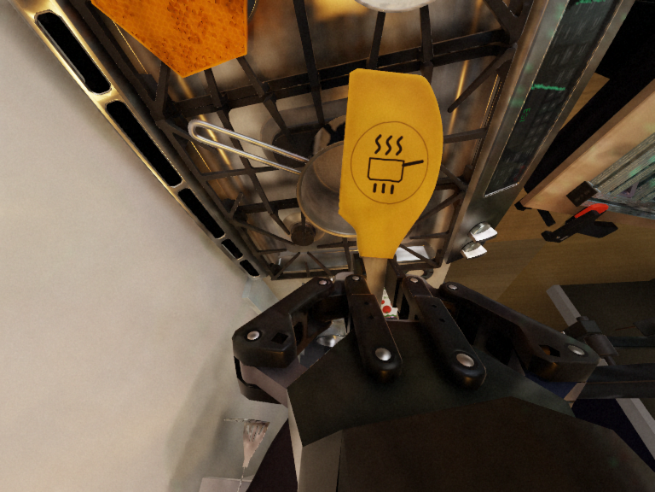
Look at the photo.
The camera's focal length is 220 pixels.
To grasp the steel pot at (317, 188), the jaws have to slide left.
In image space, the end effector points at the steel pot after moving up.
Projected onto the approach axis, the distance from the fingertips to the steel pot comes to 11 in.
